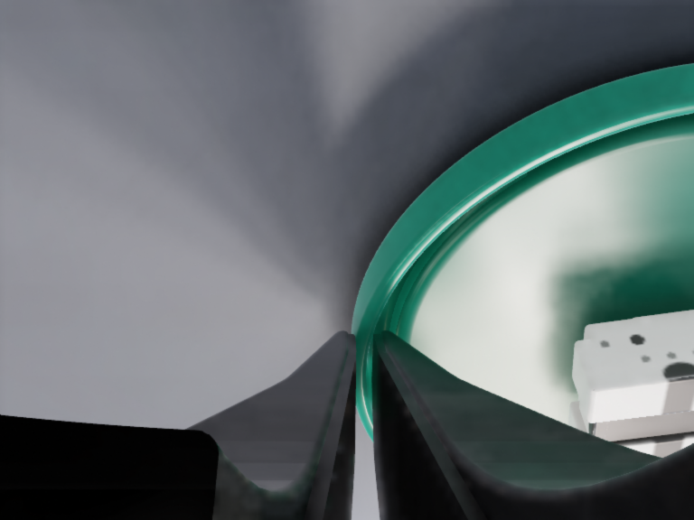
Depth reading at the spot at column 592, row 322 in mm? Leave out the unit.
115
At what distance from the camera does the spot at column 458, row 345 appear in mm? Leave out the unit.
117
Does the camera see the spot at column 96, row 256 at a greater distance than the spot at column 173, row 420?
no
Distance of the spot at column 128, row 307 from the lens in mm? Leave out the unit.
124
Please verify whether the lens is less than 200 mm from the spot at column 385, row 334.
yes
